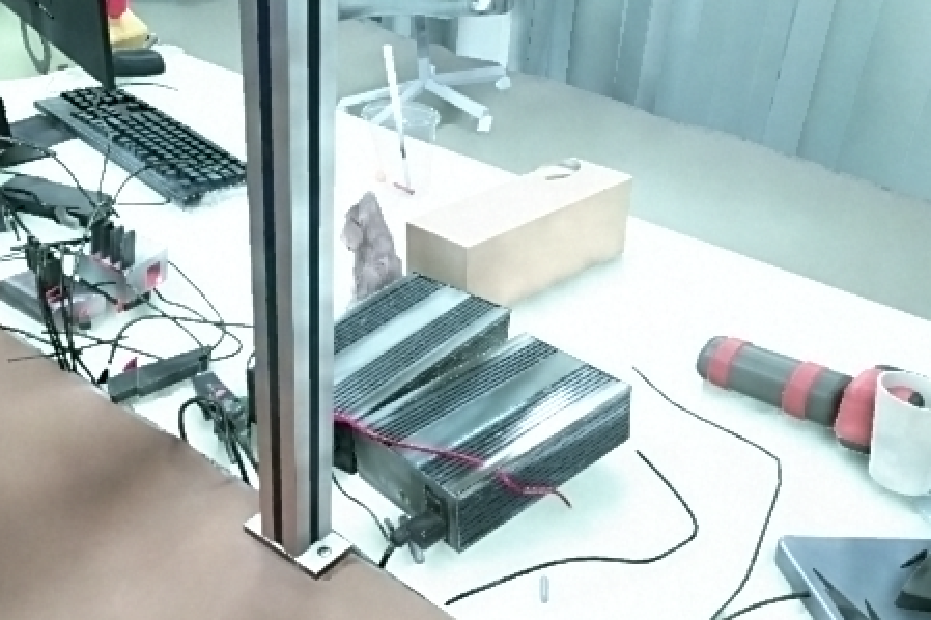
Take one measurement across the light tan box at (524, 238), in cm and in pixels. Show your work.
Actual size ≈ 12.8 cm
Edge pixels: (502, 184), (545, 288)
Size in pixels = √((545 − 502)² + (288 − 184)²) = 113 px
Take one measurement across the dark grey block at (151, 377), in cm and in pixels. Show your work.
Actual size ≈ 10.6 cm
Edge pixels: (108, 392), (211, 358)
Size in pixels = √((211 − 108)² + (392 − 358)²) = 108 px
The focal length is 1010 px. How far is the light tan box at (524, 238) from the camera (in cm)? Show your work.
Distance = focal length × actual size ÷ size in pixels = 1010 × 12.8 ÷ 113 = 114.4 cm
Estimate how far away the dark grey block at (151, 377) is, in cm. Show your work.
Distance = focal length × actual size ÷ size in pixels = 1010 × 10.6 ÷ 108 = 99.1 cm
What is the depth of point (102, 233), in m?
1.048
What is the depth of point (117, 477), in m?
0.832
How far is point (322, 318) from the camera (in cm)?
66.5
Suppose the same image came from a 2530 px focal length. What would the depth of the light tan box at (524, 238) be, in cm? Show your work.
Distance = focal length × actual size ÷ size in pixels = 2530 × 12.8 ÷ 113 = 286.6 cm
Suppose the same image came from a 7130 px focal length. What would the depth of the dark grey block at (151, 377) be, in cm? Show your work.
Distance = focal length × actual size ÷ size in pixels = 7130 × 10.6 ÷ 108 = 699.8 cm
